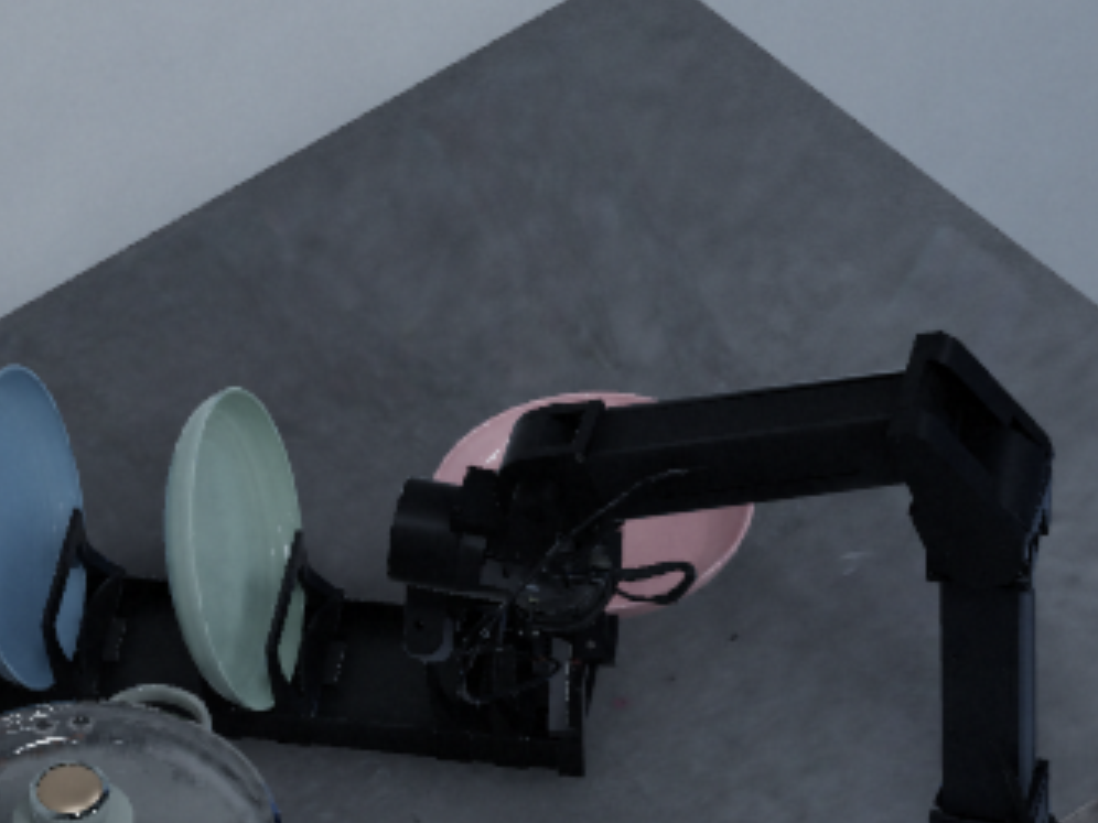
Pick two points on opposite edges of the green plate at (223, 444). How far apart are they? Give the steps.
True span ≈ 19.9 cm
Edge pixels: (233, 386), (233, 703)
Span in the image = 703 - 386 = 317 px
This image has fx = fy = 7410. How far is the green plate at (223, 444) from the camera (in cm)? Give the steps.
Depth = focal length × true span / span in the image = 7410 × 19.9 / 317 = 465.2 cm
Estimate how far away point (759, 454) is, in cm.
407.4
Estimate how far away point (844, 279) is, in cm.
478.5
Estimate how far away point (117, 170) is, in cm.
479.2
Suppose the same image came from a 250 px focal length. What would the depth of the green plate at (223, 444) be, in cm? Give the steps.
Depth = focal length × true span / span in the image = 250 × 19.9 / 317 = 15.7 cm
